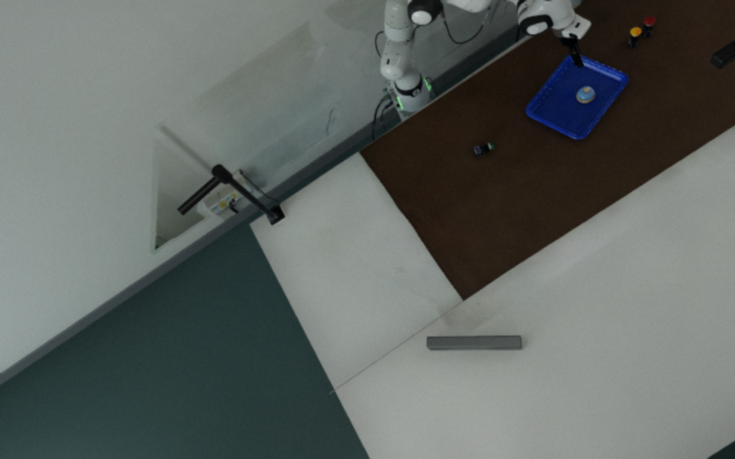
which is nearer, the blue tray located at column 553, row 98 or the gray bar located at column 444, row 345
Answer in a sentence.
The gray bar is nearer.

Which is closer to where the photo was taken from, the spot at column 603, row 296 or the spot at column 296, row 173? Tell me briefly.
the spot at column 603, row 296

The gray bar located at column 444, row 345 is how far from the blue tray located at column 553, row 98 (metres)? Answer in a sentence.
They're about 1.08 m apart.

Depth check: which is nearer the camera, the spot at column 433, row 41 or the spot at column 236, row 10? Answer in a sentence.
Pretty sure it's the spot at column 236, row 10.

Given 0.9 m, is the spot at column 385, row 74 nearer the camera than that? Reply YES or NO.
NO

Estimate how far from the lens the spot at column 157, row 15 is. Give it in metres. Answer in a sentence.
It's about 2.04 m away.

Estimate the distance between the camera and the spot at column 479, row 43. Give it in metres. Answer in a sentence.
It's about 3.13 m away.

